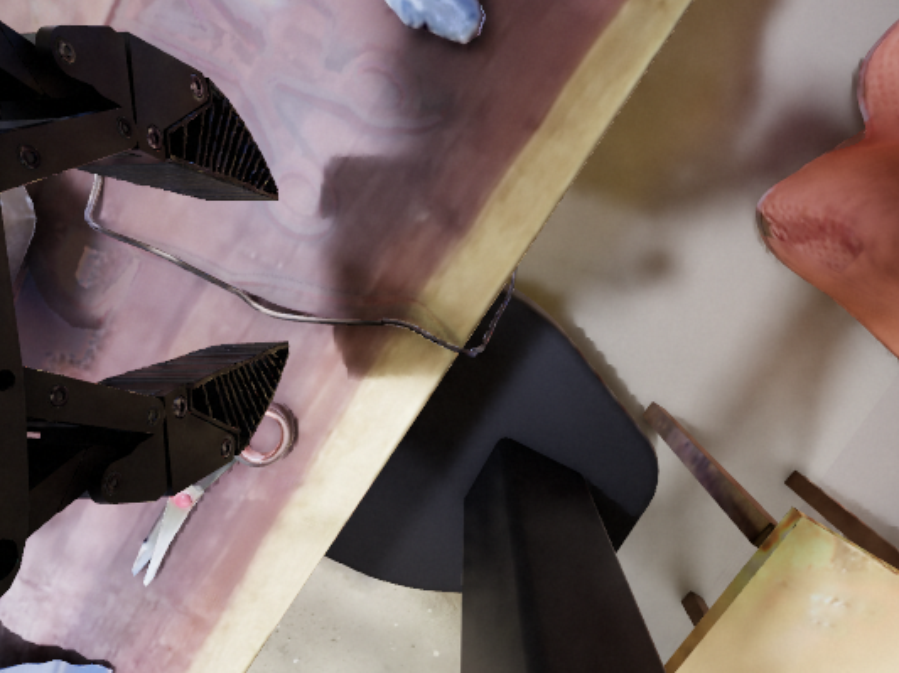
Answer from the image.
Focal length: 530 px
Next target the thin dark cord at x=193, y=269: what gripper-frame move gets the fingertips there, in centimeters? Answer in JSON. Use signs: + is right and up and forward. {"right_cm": -6.4, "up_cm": 0.1, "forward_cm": 7.0}
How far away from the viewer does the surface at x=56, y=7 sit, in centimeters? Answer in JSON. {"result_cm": 23.9}
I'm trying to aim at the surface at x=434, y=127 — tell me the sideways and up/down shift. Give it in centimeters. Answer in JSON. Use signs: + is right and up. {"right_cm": 5.6, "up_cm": 6.7}
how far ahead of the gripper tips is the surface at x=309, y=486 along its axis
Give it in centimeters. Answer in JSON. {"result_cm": 8.8}
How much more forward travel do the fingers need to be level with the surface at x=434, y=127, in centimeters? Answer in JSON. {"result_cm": 7.4}
